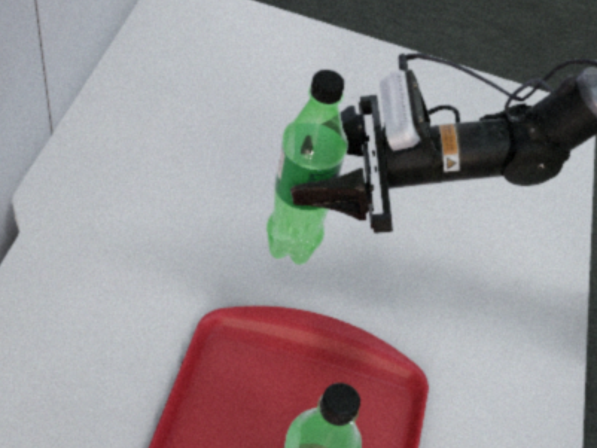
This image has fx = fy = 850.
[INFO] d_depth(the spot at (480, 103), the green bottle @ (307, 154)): 45 cm
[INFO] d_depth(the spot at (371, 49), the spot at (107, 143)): 20 cm
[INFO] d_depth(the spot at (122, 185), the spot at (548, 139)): 26 cm
